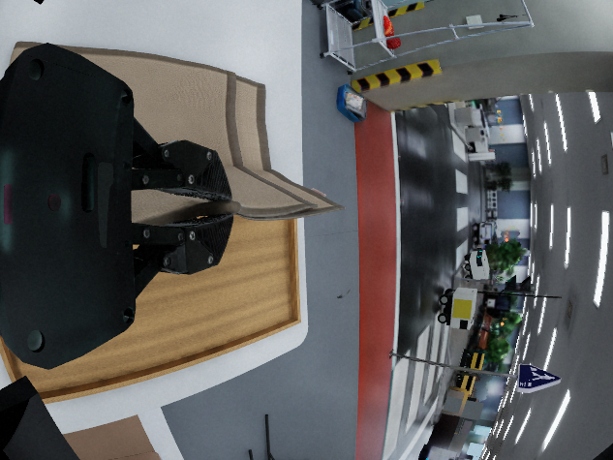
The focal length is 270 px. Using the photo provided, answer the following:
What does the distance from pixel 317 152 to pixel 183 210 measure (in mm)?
1709

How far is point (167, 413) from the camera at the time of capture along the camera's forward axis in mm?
1011

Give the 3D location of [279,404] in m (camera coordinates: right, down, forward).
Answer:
(-0.197, 1.170, 1.578)

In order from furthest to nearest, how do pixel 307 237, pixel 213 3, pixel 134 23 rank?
pixel 307 237, pixel 213 3, pixel 134 23

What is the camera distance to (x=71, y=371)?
0.224m

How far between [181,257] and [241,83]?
0.393m

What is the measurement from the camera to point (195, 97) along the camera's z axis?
1.146ft

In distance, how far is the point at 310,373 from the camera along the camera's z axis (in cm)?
181.2

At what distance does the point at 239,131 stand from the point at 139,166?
1.133ft

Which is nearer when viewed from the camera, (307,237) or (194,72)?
(194,72)

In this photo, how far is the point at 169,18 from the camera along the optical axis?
299 millimetres

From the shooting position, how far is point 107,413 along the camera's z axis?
0.257 m

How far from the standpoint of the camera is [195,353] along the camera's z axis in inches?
14.46

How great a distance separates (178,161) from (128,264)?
0.065 m

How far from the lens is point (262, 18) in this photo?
43.2 centimetres

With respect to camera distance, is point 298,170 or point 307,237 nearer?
point 298,170

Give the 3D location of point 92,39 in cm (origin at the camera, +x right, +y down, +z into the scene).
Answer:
(-29.5, -24.8, 22.2)

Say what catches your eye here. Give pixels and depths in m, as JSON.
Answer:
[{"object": "rack", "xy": [352, 46], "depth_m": 1.636}, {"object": "wooden tray wall", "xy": [85, 389], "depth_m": 0.225}]
